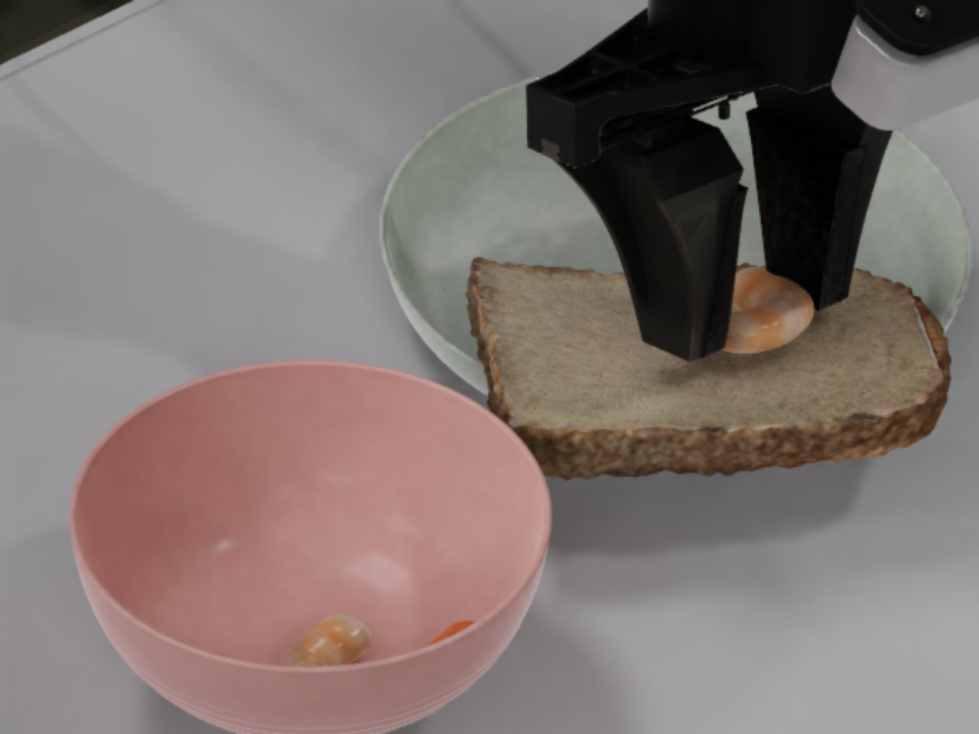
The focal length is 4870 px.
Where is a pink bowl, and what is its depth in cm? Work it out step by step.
Position in the image: (444, 496)
Endpoints: (74, 552), (546, 552)
Size in the image = 546 - 74 = 472 px
Real size ≈ 12.8 cm
Depth = focal length · real size / size in the image = 4870 · 12.8 / 472 = 132.1 cm
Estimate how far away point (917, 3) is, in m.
1.305
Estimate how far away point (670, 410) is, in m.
1.391
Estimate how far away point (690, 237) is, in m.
1.359
